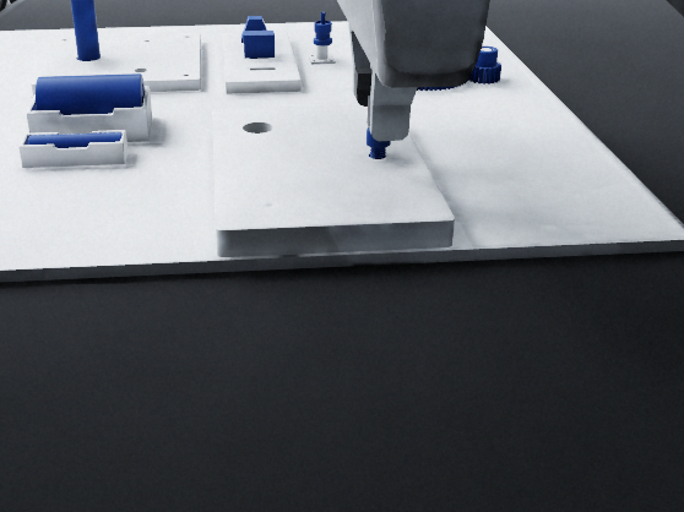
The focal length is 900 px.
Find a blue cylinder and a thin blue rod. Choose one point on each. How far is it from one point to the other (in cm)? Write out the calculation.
Blue cylinder: pixel (85, 22), depth ≈ 60.9 cm
Thin blue rod: pixel (74, 137), depth ≈ 48.6 cm
Difference in the image plane ≈ 9.9 cm
Depth difference = 60.9 − 48.6 = 12.3 cm
Distance = √(difference in the image plane² + depth difference²) = √(9.9² + 12.3²) = 15.8 cm
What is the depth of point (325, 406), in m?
0.321
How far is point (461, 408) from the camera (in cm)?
31.9
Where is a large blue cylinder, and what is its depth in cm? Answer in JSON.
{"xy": [108, 92], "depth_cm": 50.7}
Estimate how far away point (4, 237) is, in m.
0.417
